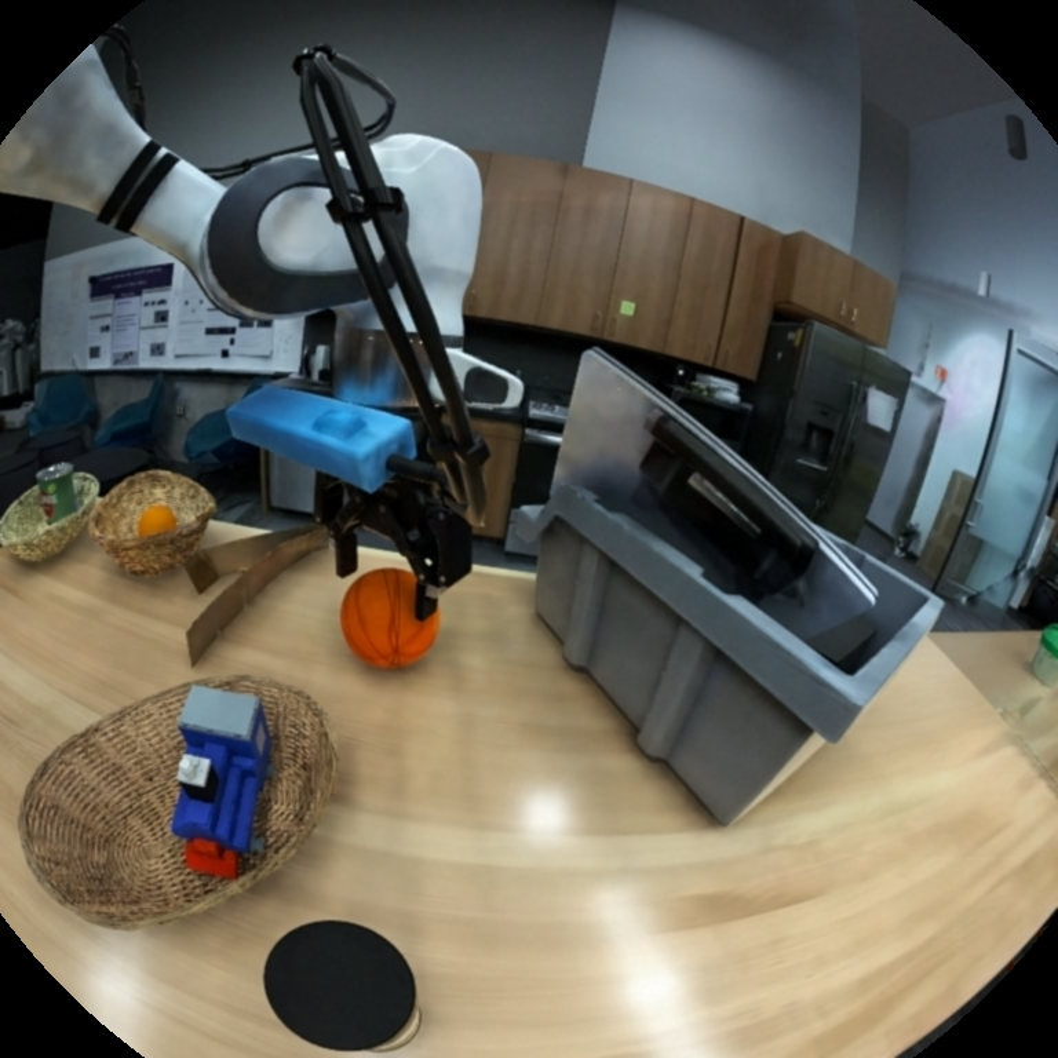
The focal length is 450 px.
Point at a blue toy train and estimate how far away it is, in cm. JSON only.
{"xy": [227, 813], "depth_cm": 17.1}
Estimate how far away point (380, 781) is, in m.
0.27
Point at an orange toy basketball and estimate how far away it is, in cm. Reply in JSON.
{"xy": [394, 627], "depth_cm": 33.8}
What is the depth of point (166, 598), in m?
0.37
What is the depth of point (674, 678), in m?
0.29
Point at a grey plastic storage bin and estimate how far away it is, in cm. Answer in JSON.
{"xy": [635, 634], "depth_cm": 34.0}
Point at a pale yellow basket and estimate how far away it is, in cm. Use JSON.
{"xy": [46, 540], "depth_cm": 32.5}
